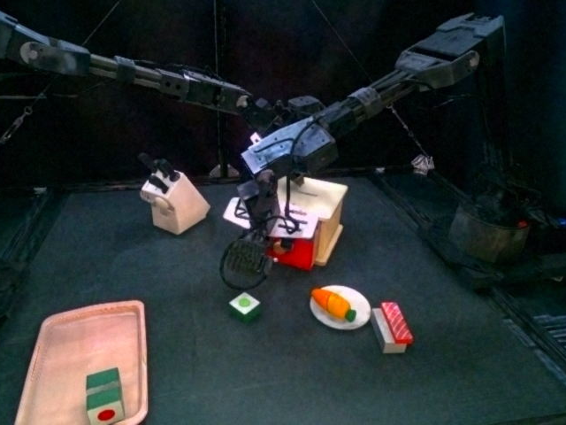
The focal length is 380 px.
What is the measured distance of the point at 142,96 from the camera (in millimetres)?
900

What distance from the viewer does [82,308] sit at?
60.3 centimetres

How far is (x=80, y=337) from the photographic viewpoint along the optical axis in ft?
1.862

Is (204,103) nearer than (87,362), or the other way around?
(87,362)

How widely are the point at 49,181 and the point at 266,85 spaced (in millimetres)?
597

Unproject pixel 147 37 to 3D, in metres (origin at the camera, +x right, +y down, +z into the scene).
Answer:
(-0.300, -0.386, 0.842)

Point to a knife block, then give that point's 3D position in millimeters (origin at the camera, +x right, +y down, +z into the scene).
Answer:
[175, 197], at (-217, -29, 769)

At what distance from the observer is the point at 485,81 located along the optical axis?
571 mm

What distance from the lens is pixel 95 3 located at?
2.586 ft

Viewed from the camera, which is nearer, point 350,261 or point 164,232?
point 350,261

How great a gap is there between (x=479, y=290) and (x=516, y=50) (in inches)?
20.61

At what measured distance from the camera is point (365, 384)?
0.531 metres

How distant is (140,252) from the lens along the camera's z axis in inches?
29.86

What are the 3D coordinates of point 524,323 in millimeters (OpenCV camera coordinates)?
(388, 178, 629)

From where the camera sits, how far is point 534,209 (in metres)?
0.803

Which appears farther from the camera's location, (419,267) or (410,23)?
(410,23)

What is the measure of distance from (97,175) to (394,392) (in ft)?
2.748

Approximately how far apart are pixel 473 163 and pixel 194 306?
0.801 m

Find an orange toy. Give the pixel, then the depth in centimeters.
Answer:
(340, 305), 61.2 centimeters

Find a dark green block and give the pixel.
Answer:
(104, 405)
